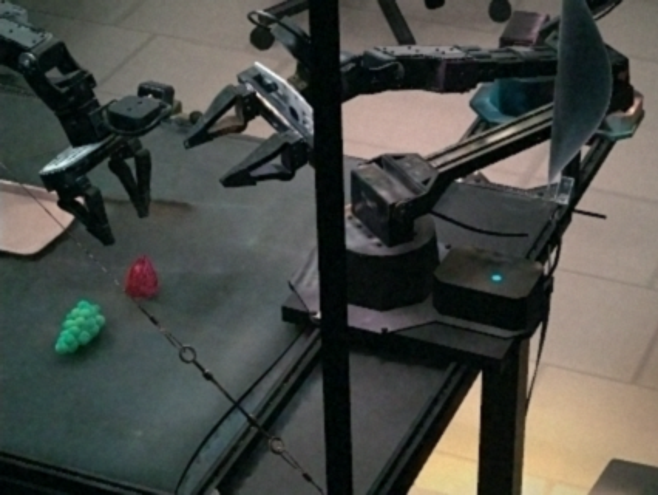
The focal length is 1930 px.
narrower than 0.074 m, the red fruit? True or false? Answer: true
Please check if the green grapes's width goes beyond 0.02 m. True or false? Answer: true
How long is the red fruit, as best you can tell, in metres? Answer: 0.05 m
What's the length of the vector from the red fruit near (138, 288) to the green grapes near (76, 333), in metres? Answer: 0.13 m
